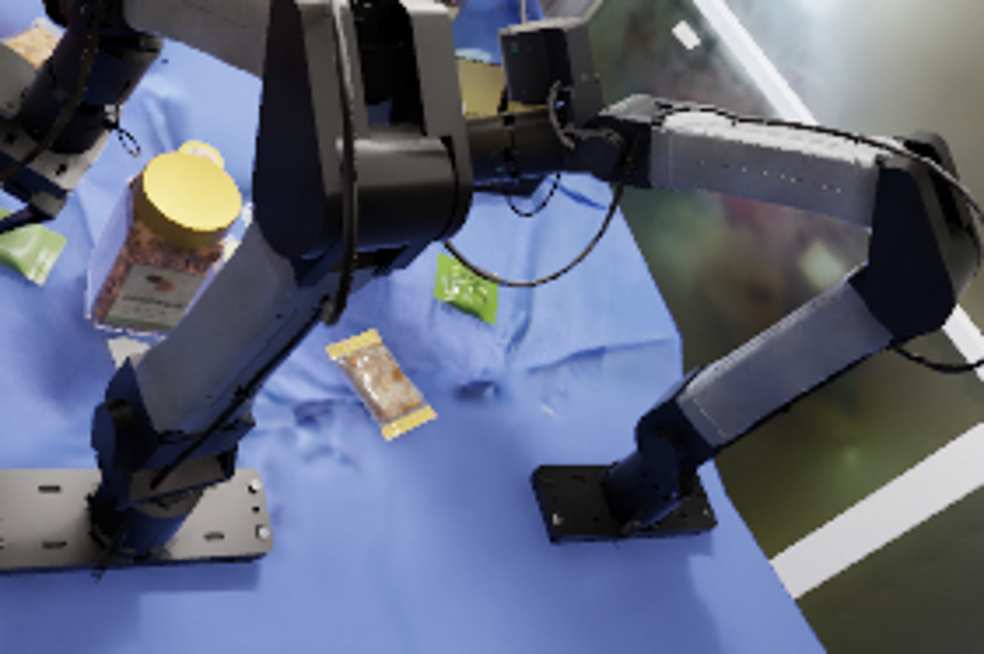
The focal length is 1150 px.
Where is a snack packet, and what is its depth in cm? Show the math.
Location: (355, 368)
Edges: (348, 339), (412, 428)
Apparent size = √((412 - 348)² + (428 - 339)²) = 110 px
Actual size ≈ 9.9 cm
Distance from the camera = focal length · actual size / apparent size = 1150 · 9.9 / 110 = 103.5 cm
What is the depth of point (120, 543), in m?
0.762
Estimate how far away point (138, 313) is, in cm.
89.2
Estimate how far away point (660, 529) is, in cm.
106.3
